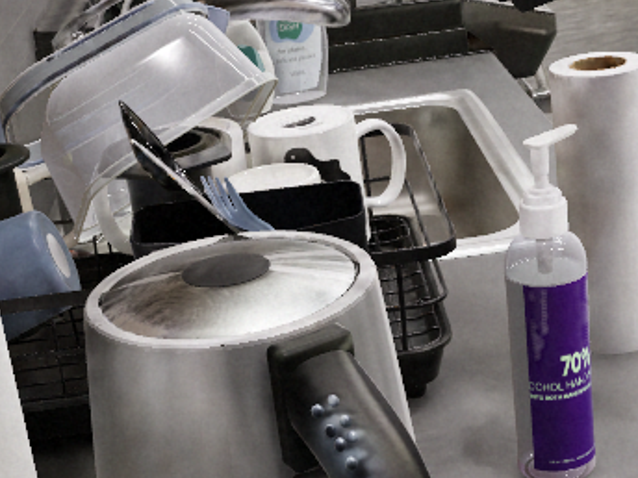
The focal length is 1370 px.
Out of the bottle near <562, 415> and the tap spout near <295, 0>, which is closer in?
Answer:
The bottle.
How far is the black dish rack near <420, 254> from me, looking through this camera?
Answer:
Around 877 millimetres.
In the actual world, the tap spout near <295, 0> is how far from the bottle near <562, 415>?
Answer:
Around 672 millimetres.
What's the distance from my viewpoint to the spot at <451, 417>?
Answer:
Around 920 millimetres.
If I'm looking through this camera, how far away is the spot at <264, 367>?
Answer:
Around 501 millimetres.
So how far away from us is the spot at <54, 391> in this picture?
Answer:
Around 999 millimetres.
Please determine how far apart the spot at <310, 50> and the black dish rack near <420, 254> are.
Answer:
Around 901 millimetres.
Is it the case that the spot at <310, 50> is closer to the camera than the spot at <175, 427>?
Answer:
No.
